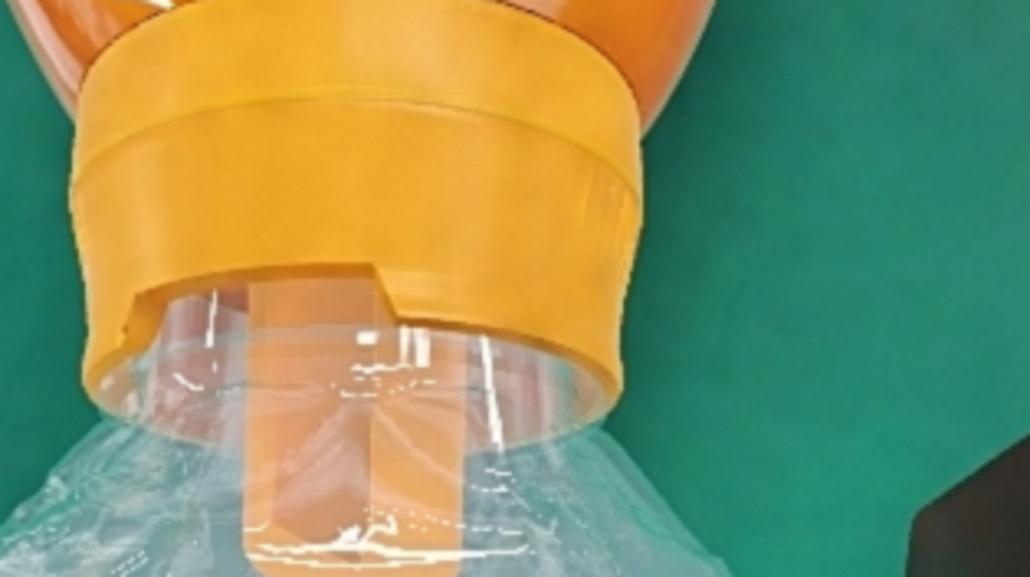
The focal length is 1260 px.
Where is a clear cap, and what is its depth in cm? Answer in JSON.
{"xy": [362, 509], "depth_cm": 8.4}
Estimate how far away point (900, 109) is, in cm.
14.9
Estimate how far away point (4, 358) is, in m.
0.176
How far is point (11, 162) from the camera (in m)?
0.188
